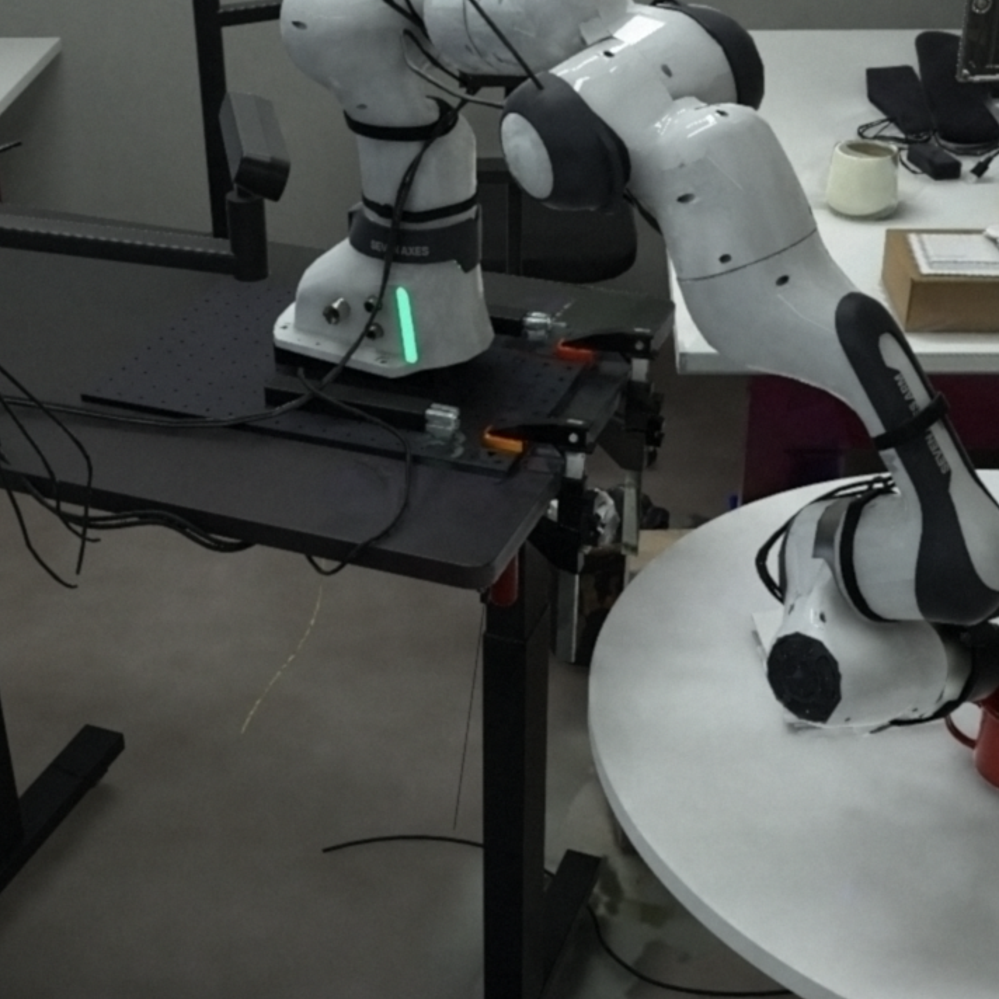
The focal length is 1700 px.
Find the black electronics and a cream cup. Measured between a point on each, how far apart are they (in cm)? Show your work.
Black electronics: pixel (959, 107), depth ≈ 304.5 cm
Cream cup: pixel (872, 173), depth ≈ 262.3 cm
Difference in the image plane ≈ 33.6 cm
Depth difference = 304.5 - 262.3 = 42.2 cm
Total distance = √(difference in the image plane² + depth difference²) = √(33.6² + 42.2²) = 53.9 cm
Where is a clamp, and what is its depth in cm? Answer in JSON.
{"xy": [571, 526], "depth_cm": 161.9}
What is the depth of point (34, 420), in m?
1.707
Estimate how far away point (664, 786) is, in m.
1.527
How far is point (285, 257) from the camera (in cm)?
205.6
